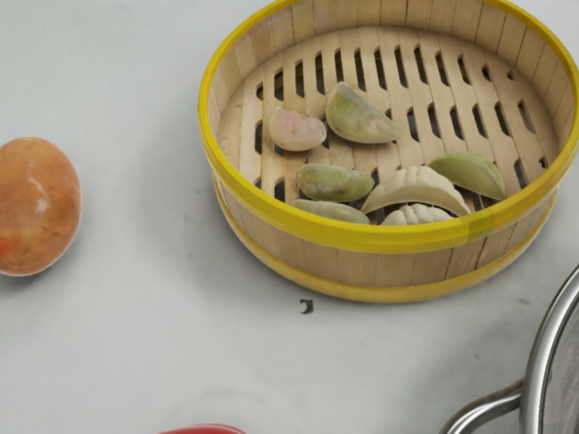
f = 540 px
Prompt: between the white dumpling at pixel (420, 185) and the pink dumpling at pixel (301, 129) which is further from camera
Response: pink dumpling

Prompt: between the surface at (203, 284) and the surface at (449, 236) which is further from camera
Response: surface at (203, 284)

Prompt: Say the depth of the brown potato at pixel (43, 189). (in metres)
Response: 0.30

